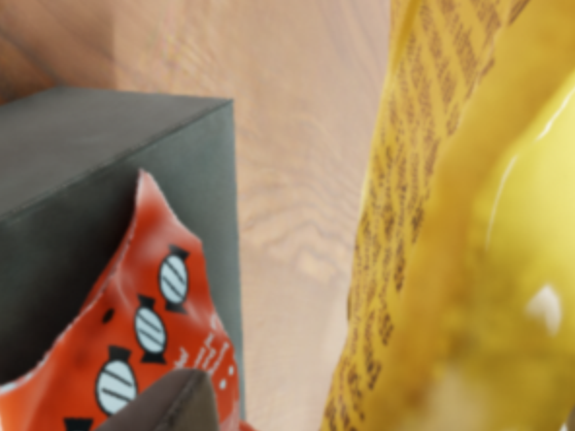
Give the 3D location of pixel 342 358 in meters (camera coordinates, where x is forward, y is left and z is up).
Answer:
(0.069, -0.005, -0.012)

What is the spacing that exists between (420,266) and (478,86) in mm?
12

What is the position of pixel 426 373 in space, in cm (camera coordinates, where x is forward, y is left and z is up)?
(5.2, -0.9, -1.0)

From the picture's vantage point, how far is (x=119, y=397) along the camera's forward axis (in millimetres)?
247

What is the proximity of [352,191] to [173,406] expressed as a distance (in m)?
0.74

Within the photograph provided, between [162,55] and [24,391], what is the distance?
270mm

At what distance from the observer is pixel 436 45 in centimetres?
6.8

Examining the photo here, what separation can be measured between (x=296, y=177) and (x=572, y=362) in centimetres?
60.9

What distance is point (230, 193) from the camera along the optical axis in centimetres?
35.0

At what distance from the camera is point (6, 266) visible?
0.23 meters

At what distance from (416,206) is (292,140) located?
0.59 m

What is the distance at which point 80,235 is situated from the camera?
25.6 cm

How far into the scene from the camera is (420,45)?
74 millimetres

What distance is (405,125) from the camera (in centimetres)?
7.4

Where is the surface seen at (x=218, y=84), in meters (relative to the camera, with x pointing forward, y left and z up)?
(0.513, 0.041, 0.080)

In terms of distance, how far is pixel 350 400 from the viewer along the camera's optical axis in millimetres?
61

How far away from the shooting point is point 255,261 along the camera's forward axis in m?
0.60

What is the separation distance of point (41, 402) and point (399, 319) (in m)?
0.19
